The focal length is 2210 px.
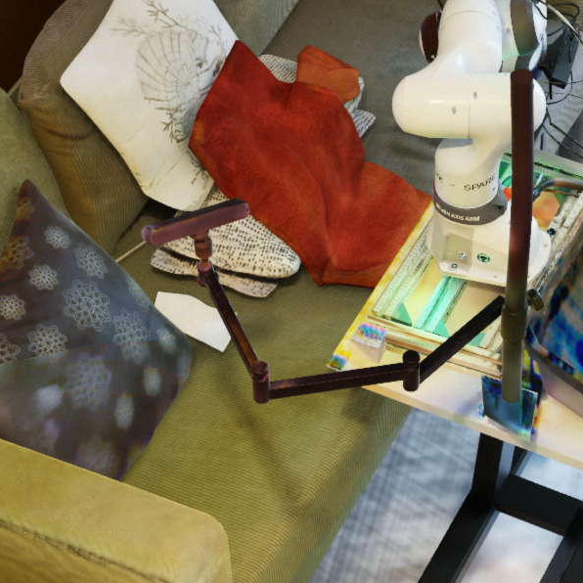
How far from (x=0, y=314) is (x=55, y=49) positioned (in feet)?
1.970

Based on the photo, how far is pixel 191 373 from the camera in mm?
4241

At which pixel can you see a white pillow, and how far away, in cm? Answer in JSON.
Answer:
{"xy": [162, 41], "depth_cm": 427.6}

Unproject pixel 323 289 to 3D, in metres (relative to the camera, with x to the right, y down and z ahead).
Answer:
(0.062, -0.005, 4.333)

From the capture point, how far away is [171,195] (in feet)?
14.159

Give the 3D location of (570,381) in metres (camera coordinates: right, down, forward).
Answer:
(0.453, 0.145, 3.578)

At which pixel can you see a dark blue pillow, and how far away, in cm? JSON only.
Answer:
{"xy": [75, 384], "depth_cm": 397.9}

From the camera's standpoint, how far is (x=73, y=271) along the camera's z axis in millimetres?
4049

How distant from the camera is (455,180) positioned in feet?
12.374

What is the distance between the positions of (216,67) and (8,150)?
1.661ft

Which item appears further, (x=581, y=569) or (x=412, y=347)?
(x=581, y=569)

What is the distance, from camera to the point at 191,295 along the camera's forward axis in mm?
4367

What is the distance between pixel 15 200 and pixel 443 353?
40.64 inches

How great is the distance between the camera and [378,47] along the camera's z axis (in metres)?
4.813

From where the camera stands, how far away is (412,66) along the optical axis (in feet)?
15.643

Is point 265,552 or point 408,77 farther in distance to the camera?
point 265,552

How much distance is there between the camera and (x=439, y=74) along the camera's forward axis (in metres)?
3.678

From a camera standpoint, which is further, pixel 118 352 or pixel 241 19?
pixel 241 19

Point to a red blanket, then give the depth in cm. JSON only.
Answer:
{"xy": [246, 132], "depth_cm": 437.0}

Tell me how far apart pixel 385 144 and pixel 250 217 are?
18.19 inches
